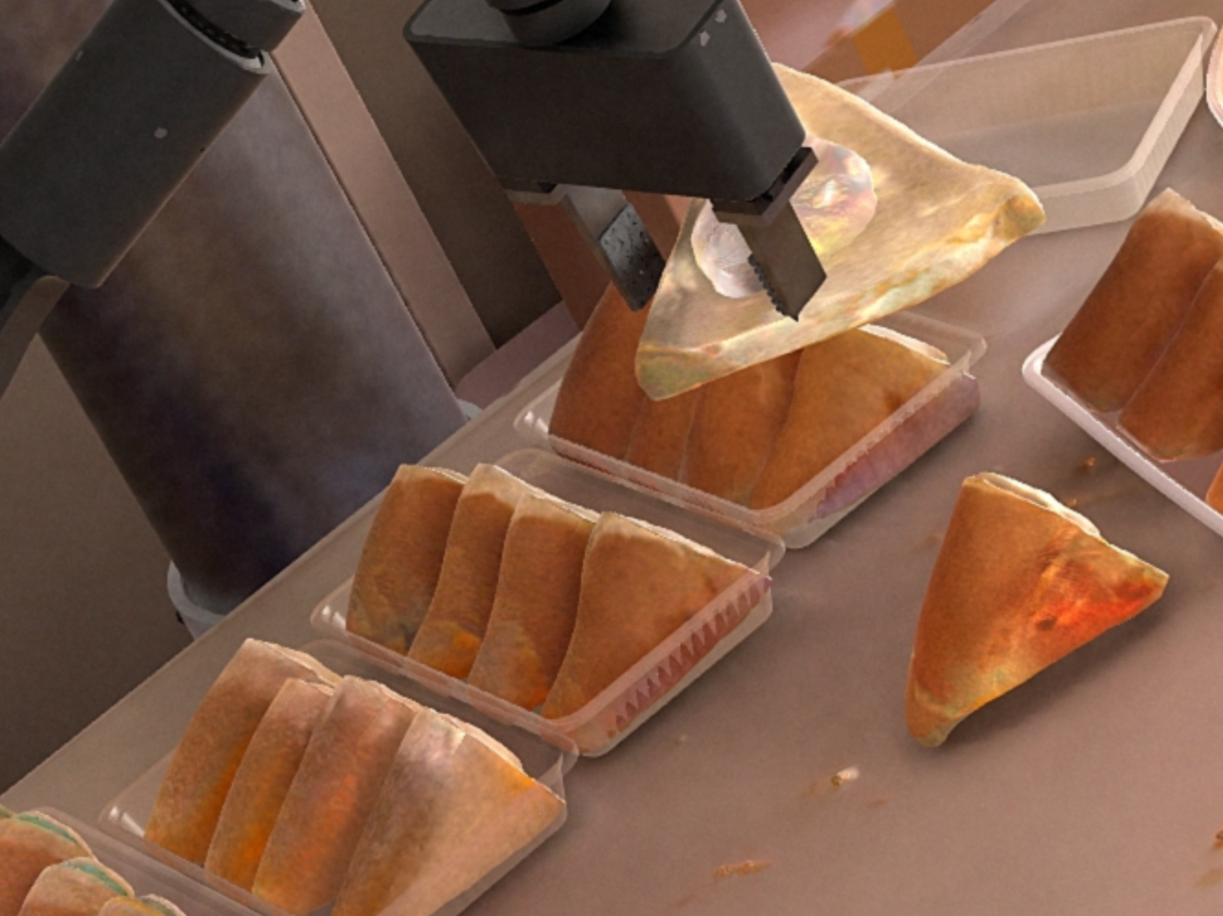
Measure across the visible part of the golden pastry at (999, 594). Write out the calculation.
Actual size ≈ 6.6 cm
Edges: (950, 520), (1046, 665)
Size in the image = √((1046 − 950)² + (665 − 520)²) = 174 px
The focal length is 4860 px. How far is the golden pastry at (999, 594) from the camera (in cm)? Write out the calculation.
Distance = focal length × actual size / size in the image = 4860 × 6.6 / 174 = 184.3 cm
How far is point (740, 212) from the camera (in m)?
1.812
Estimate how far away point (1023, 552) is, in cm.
181.4
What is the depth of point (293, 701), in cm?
194.2
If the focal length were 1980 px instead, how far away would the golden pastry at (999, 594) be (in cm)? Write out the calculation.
Distance = focal length × actual size / size in the image = 1980 × 6.6 / 174 = 75.1 cm
